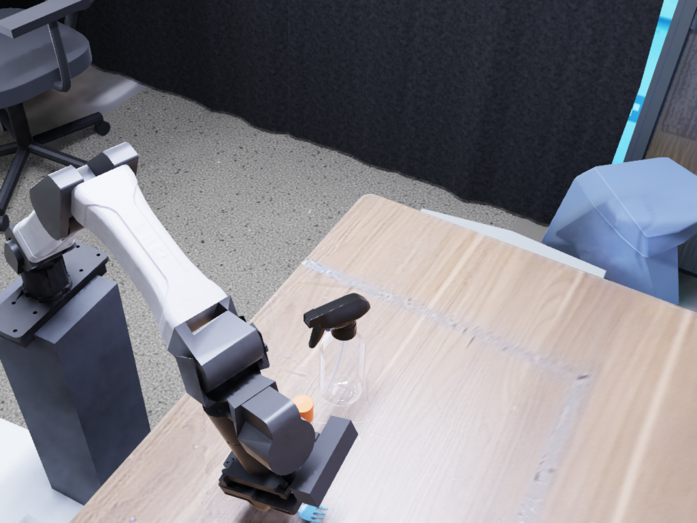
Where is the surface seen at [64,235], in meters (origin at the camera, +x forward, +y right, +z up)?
(0.869, -0.307, 0.028)

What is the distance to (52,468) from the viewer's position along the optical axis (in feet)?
4.76

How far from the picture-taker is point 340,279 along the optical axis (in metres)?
1.26

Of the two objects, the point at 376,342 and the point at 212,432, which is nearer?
the point at 212,432

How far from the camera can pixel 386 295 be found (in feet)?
4.05

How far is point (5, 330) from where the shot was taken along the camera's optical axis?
1.13 m

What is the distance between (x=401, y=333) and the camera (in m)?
1.18

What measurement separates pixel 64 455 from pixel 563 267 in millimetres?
900

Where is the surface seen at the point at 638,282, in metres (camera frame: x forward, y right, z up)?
(2.337, 0.843, -0.062)

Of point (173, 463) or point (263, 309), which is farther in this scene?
point (263, 309)

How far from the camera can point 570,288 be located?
1.26 m

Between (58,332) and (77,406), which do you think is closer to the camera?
(58,332)

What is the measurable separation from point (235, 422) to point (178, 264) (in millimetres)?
164

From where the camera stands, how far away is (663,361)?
115.5 cm

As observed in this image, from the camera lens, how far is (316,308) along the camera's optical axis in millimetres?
957

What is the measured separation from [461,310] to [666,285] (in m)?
1.30

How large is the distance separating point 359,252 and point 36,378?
1.776 feet
